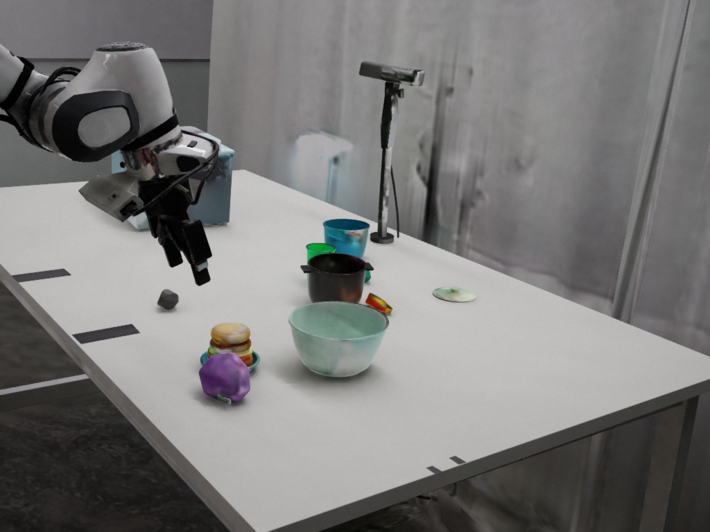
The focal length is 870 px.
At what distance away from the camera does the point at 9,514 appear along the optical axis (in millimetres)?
2310

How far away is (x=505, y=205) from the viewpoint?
2.095 metres

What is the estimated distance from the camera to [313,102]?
2689 mm

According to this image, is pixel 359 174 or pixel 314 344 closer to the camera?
pixel 314 344

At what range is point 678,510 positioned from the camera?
1870mm

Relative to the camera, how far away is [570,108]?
193.1 cm

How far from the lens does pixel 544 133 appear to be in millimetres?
1983

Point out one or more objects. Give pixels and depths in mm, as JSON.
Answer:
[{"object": "black cooking pot", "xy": [333, 269], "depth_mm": 1753}, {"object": "pale green bowl", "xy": [344, 348], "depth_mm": 1335}, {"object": "pale green lid", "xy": [442, 294], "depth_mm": 1790}, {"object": "purple toy vegetable", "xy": [228, 371], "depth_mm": 1261}]

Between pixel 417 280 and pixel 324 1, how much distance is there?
1115 millimetres

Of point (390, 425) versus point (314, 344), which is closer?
point (390, 425)

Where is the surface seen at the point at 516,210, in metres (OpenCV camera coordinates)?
(0.384, -0.131, 2.065)

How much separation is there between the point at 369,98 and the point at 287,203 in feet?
1.254

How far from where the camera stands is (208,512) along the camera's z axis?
2369 millimetres

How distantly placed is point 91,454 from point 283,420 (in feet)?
5.238

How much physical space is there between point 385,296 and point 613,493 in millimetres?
717

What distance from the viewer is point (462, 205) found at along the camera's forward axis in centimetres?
223.9

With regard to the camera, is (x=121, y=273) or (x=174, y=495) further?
(x=174, y=495)

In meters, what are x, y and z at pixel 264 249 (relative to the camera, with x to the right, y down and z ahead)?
(-0.214, -0.040, 2.048)
